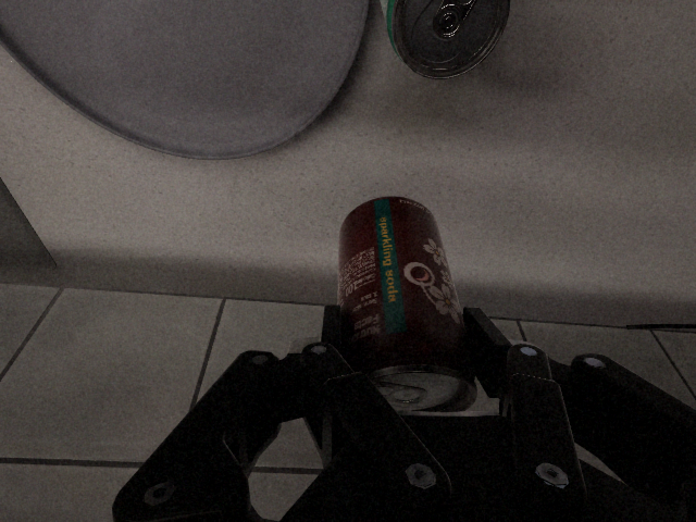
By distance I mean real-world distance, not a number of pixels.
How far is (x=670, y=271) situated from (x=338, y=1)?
1.589 ft

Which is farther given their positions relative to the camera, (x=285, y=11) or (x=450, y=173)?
(x=450, y=173)

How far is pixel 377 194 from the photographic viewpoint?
370 millimetres

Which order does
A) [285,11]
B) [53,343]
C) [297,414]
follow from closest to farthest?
[297,414] < [285,11] < [53,343]

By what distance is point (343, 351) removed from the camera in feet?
0.488

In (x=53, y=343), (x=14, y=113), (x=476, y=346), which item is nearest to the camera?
(x=476, y=346)

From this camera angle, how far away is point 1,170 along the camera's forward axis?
13.84 inches

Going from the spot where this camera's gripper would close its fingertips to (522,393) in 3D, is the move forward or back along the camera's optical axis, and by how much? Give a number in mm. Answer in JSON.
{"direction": "back", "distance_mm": 78}

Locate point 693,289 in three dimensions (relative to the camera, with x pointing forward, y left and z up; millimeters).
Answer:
(475, -444, -37)

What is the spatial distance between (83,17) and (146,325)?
12.46 inches

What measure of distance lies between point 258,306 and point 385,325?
370mm

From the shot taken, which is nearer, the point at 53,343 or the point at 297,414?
the point at 297,414

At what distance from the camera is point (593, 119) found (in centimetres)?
31.3

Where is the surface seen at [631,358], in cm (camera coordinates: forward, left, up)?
(49.7, -38.1, -13.1)

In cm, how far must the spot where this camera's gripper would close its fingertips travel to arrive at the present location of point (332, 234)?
24.7

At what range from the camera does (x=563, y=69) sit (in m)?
0.285

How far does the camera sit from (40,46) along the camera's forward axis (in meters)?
0.269

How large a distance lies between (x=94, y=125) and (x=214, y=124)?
106 millimetres

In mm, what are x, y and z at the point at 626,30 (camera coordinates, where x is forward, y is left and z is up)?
(266, -201, 166)

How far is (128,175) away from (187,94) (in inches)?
4.44

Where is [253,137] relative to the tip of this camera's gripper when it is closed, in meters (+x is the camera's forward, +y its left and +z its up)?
(0.147, 0.105, 0.135)

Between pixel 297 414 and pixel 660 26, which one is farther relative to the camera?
pixel 660 26

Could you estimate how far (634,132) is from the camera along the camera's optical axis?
1.055ft

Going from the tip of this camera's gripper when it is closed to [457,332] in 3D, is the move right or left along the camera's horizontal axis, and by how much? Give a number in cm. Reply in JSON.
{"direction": "right", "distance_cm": 1.9}

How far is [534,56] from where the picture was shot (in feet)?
0.913

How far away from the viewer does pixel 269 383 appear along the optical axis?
109 millimetres

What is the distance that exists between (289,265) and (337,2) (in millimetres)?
274
